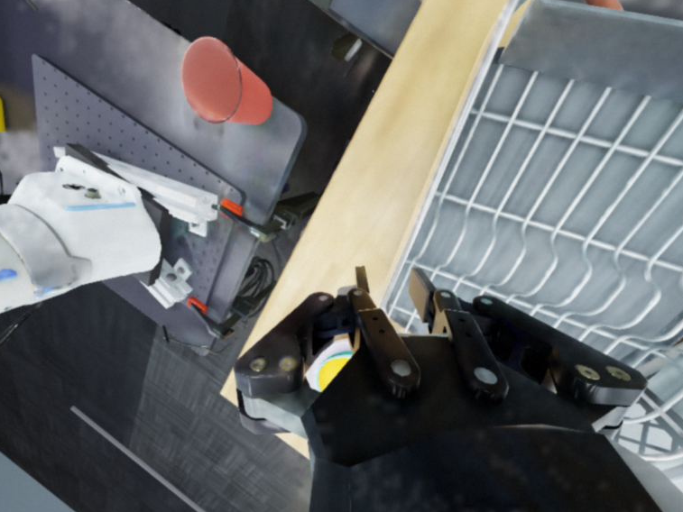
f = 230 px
The point at (607, 301) closer than the point at (611, 320)? (Y/N)

Y

closer to camera: the red cup near (212, 73) or the point at (356, 508)? Tell me briefly.

The point at (356, 508), it seems.

Quick sanity check: the point at (281, 341) more than 17 cm out from the camera? (Y/N)

N

Which of the point at (430, 426) and the point at (258, 123) is at the greater distance from the camera? Answer in a sentence.

The point at (258, 123) is the farther one.

From this vantage point, how far off is the point at (534, 23)? Report lengths in centimetres. Tell me briefly.

14.0 cm, roughly.

Tell me the distance between the point at (534, 23) and the point at (430, 426). Report lengths in centimetres. Tell me briefly.

Roughly 22.6 cm.

